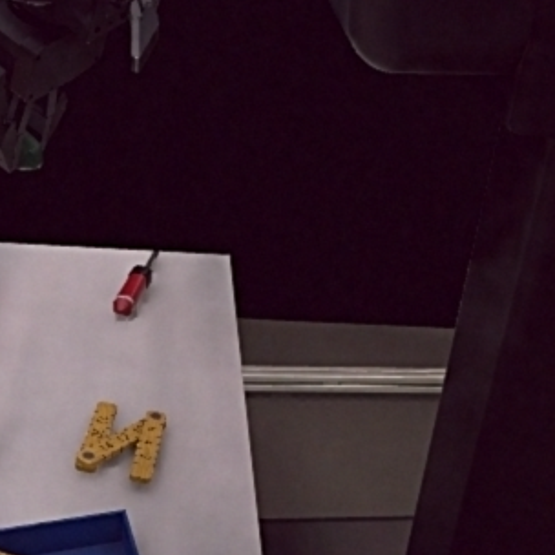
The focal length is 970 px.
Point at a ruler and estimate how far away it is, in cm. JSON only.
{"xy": [128, 437], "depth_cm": 86.3}
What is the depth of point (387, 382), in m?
2.091
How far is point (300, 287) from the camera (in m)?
2.271
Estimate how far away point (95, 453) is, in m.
0.832
